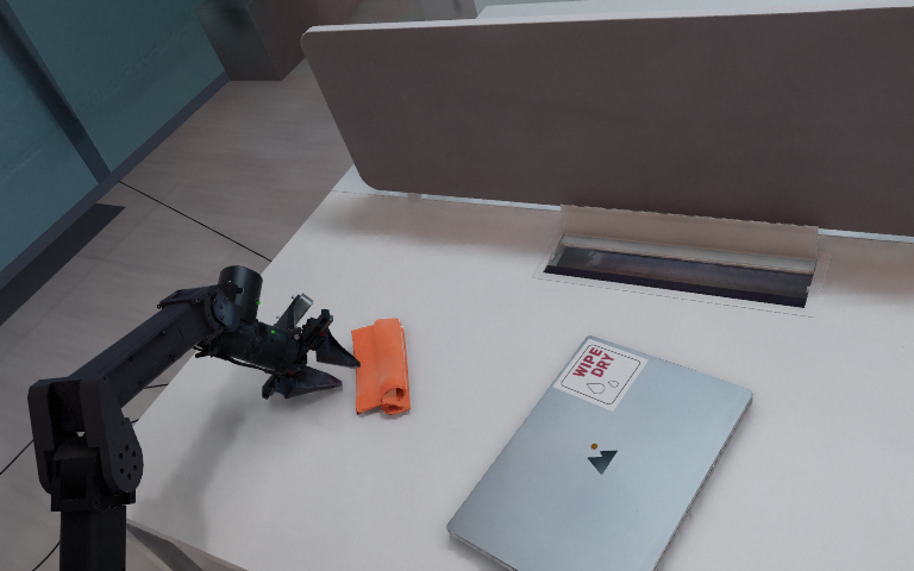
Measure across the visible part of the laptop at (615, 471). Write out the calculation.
Real span ≈ 22.8 cm
Opposite edges: (524, 419), (689, 513)
Apparent span = √((689 - 524)² + (513 - 419)²) = 190 px
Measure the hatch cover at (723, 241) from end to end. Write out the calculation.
Real span ≈ 36.4 cm
Opposite edges: (564, 228), (816, 250)
Apparent span = √((816 - 564)² + (250 - 228)²) = 253 px
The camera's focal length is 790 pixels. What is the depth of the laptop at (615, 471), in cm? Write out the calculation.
Depth = focal length · real span / apparent span = 790 · 22.8 / 190 = 94.8 cm
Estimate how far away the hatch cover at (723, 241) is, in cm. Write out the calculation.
Depth = focal length · real span / apparent span = 790 · 36.4 / 253 = 113.7 cm
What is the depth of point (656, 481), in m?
0.873
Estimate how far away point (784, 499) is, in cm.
84.2
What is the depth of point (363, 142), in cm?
137.6
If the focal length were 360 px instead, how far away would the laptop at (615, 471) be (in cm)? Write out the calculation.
Depth = focal length · real span / apparent span = 360 · 22.8 / 190 = 43.2 cm
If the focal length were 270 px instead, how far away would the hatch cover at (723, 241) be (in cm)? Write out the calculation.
Depth = focal length · real span / apparent span = 270 · 36.4 / 253 = 38.8 cm
